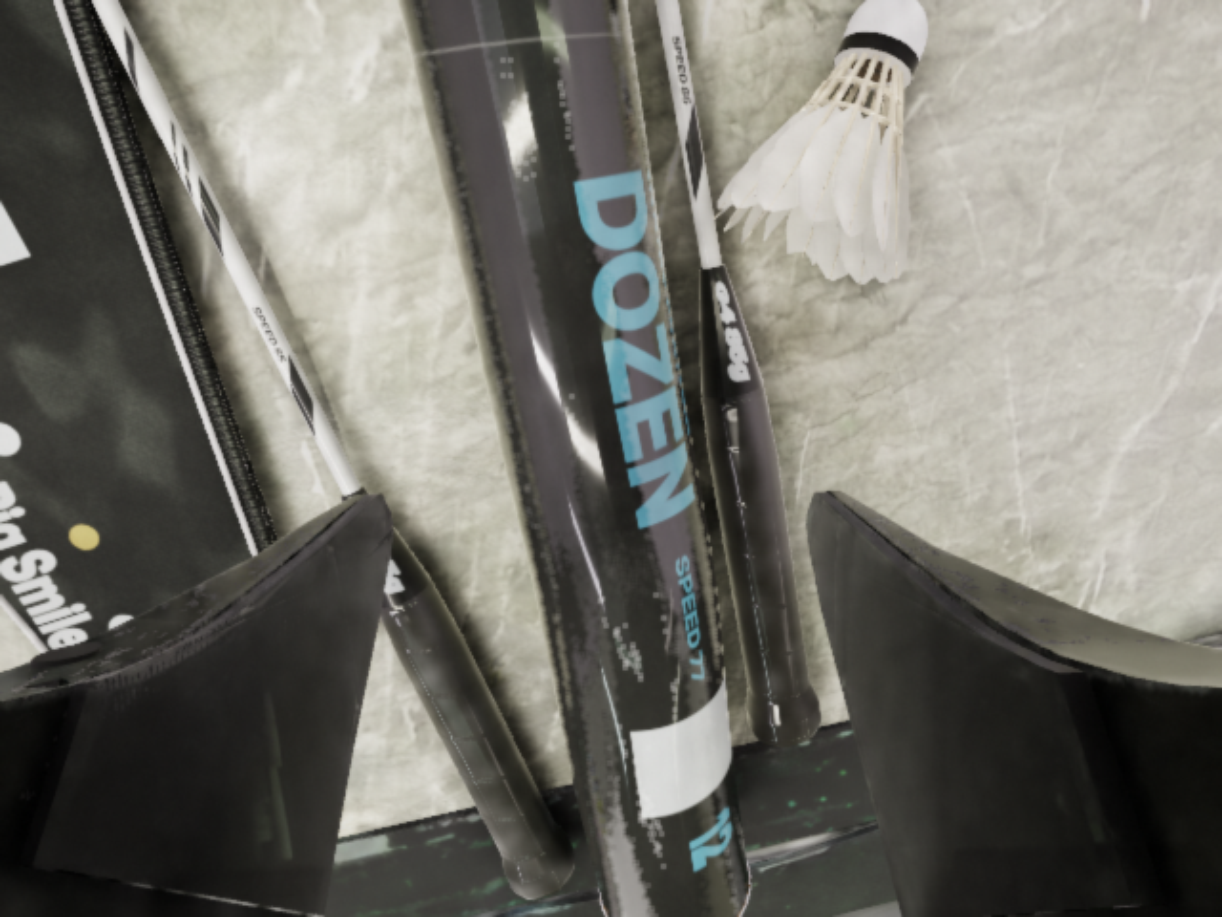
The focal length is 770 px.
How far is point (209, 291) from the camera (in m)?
0.275
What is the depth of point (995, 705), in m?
0.083
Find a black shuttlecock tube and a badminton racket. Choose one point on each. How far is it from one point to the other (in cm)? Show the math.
Black shuttlecock tube: at (600, 572), depth ≈ 24.7 cm
Badminton racket: at (413, 623), depth ≈ 29.7 cm
Offset in the image plane ≈ 7.8 cm
Depth offset = 29.7 − 24.7 = 5.0 cm
Distance = √(offset in the image plane² + depth offset²) = √(7.8² + 5.0²) = 9.3 cm
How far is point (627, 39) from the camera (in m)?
0.216
